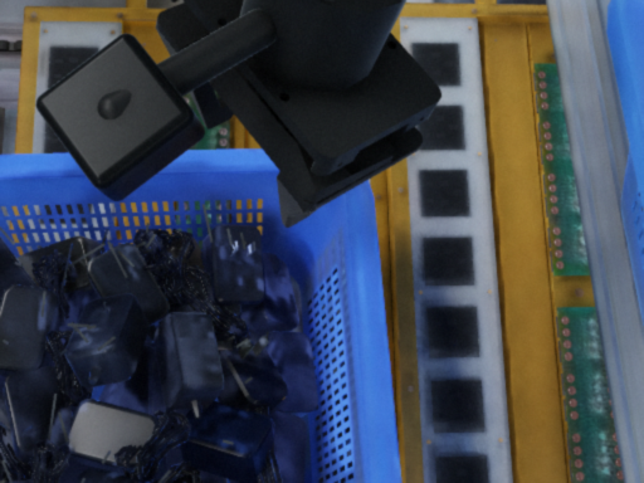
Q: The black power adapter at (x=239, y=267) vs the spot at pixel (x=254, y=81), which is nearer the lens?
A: the spot at pixel (x=254, y=81)
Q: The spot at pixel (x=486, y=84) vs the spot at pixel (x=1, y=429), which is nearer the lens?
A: the spot at pixel (x=1, y=429)
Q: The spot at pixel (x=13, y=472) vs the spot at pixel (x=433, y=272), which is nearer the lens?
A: the spot at pixel (x=13, y=472)
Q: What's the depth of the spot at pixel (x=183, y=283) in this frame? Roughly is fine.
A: 0.63 m
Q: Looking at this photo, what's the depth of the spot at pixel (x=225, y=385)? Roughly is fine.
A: 0.60 m
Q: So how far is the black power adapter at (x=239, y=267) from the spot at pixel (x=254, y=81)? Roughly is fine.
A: 0.31 m
